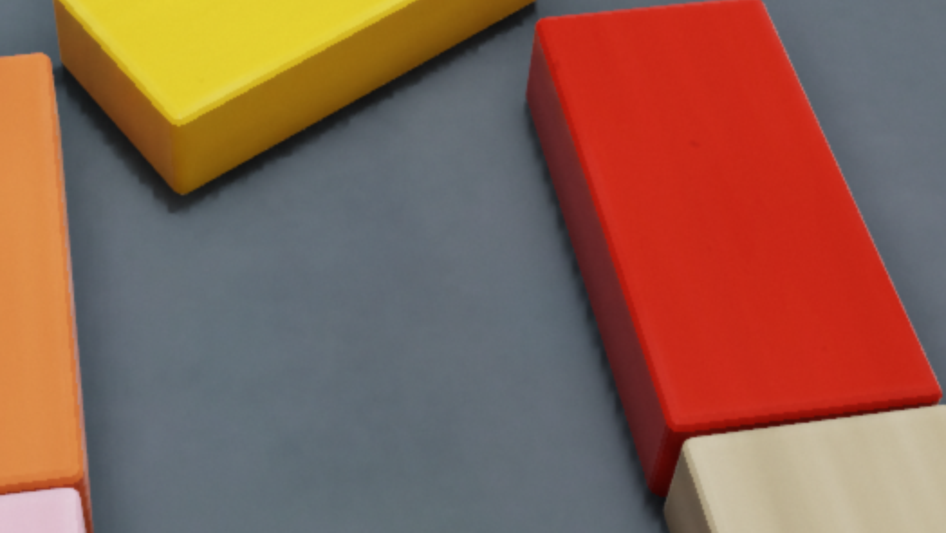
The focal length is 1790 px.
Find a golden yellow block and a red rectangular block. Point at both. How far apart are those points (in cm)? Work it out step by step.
Golden yellow block: at (226, 13), depth ≈ 22.9 cm
Red rectangular block: at (676, 176), depth ≈ 21.0 cm
Difference across the image ≈ 5.7 cm
Depth difference = 22.9 − 21.0 = 1.9 cm
Total distance = √(difference across the image² + depth difference²) = √(5.7² + 1.9²) = 6.0 cm
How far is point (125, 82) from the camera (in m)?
0.225
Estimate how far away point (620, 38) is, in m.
0.226
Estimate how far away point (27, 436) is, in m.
0.186
